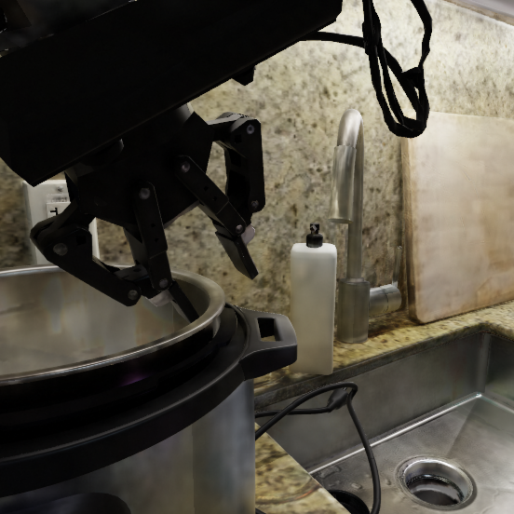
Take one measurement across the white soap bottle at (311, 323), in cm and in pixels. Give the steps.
Physical size ~ 17.6 cm
Edge pixels: (311, 373), (313, 247)
Size in pixels = sqrt((313 - 311)**2 + (373 - 247)**2) = 126 px
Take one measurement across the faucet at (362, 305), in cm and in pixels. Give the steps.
Physical size ~ 10.6 cm
Edge pixels: (361, 342), (364, 277)
Size in pixels = sqrt((364 - 361)**2 + (342 - 277)**2) = 65 px
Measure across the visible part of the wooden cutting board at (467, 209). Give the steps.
Physical size ~ 37.7 cm
Edge pixels: (464, 114), (472, 310)
Size in pixels = sqrt((472 - 464)**2 + (310 - 114)**2) = 196 px
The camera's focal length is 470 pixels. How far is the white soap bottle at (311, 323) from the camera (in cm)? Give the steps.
Depth = focal length * physical size / size in pixels = 470 * 17.6 / 126 = 65.7 cm
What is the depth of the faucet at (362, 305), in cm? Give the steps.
Depth = focal length * physical size / size in pixels = 470 * 10.6 / 65 = 76.6 cm
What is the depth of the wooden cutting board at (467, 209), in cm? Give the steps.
Depth = focal length * physical size / size in pixels = 470 * 37.7 / 196 = 90.4 cm
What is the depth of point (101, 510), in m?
0.188
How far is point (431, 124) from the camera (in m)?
0.848
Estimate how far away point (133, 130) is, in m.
0.155
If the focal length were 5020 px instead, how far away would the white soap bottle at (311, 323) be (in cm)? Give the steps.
Depth = focal length * physical size / size in pixels = 5020 * 17.6 / 126 = 701.2 cm
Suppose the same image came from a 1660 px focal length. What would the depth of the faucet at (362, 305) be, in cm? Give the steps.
Depth = focal length * physical size / size in pixels = 1660 * 10.6 / 65 = 270.7 cm
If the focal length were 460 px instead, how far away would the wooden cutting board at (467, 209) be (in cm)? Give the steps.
Depth = focal length * physical size / size in pixels = 460 * 37.7 / 196 = 88.5 cm
